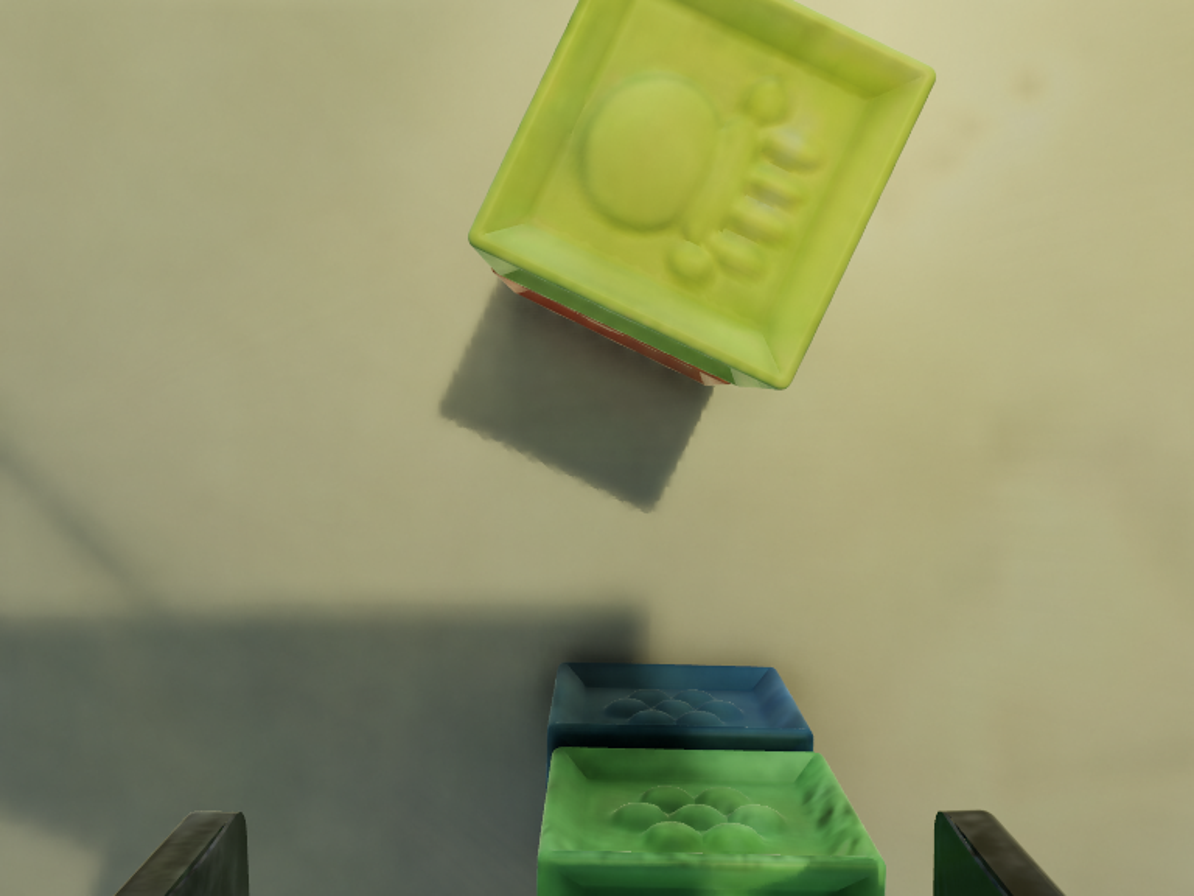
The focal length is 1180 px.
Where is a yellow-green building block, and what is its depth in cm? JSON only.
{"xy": [747, 238], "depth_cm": 18.3}
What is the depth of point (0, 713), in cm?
29.5
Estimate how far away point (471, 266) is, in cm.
28.8
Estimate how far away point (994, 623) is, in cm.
29.4
